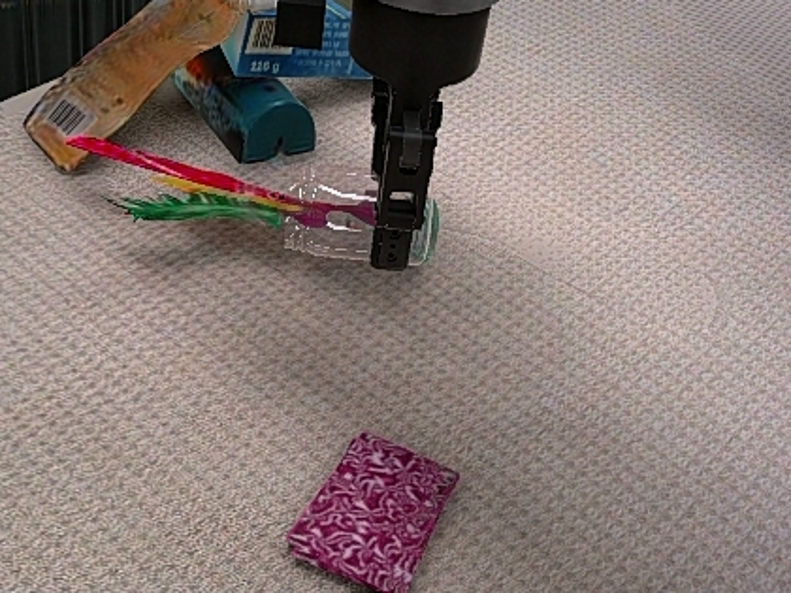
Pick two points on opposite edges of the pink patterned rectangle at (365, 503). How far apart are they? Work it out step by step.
Actual size ≈ 5.6 cm
Endpoints: (327, 480), (423, 538)
Apparent size = √((423 - 327)² + (538 - 480)²) = 112 px
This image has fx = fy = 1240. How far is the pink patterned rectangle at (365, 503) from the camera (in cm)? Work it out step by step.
Distance from the camera = focal length · actual size / apparent size = 1240 · 5.6 / 112 = 62.0 cm
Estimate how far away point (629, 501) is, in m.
0.643
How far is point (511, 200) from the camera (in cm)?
85.1
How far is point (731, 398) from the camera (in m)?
0.713
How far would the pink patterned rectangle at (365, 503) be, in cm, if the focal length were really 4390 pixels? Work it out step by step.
Distance from the camera = focal length · actual size / apparent size = 4390 · 5.6 / 112 = 219.5 cm
